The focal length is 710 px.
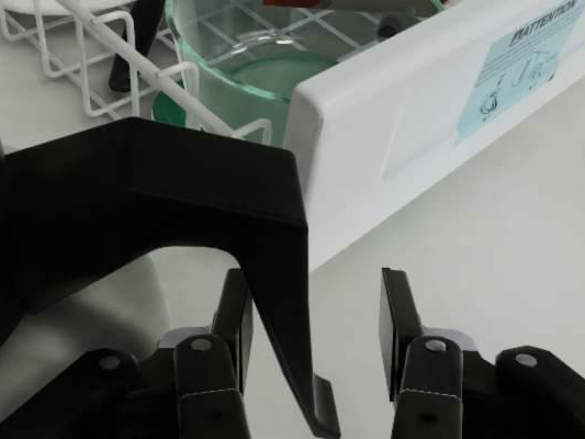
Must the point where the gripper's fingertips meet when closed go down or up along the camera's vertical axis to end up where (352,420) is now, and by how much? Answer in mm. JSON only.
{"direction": "down", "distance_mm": 63}

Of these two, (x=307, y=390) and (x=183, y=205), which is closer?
(x=183, y=205)

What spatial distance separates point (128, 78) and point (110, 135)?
268 mm

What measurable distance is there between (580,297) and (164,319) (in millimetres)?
241

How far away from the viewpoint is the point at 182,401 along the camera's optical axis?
0.13 metres

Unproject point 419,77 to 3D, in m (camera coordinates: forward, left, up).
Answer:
(0.264, -0.048, 0.053)

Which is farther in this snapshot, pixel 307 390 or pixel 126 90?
pixel 126 90

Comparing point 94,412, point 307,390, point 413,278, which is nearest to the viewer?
point 94,412

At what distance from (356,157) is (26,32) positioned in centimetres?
27.8

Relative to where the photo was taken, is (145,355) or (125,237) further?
(145,355)

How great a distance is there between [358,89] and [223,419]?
0.479 feet

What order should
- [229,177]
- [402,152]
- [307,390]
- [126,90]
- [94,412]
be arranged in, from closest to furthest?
[94,412] < [229,177] < [307,390] < [402,152] < [126,90]

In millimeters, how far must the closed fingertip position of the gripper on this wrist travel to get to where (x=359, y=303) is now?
148

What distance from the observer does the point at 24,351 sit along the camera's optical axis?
0.17 metres

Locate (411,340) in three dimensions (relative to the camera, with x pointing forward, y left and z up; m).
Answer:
(0.159, -0.027, -0.027)

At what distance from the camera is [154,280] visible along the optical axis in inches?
8.46

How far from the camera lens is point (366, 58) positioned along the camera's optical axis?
25.0 centimetres

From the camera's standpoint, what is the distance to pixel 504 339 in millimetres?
339

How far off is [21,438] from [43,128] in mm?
302

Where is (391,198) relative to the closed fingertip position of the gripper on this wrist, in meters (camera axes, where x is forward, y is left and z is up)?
(0.122, -0.038, 0.032)

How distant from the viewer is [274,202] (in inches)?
6.28

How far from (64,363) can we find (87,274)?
0.02 meters

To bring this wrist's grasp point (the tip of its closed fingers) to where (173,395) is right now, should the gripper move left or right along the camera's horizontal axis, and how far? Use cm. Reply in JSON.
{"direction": "left", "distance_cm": 3.1}

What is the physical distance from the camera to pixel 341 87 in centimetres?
23.8

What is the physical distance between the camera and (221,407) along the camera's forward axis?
0.413 ft

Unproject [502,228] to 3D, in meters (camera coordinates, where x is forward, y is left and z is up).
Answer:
(0.390, -0.116, -0.005)

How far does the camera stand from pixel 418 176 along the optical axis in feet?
1.08
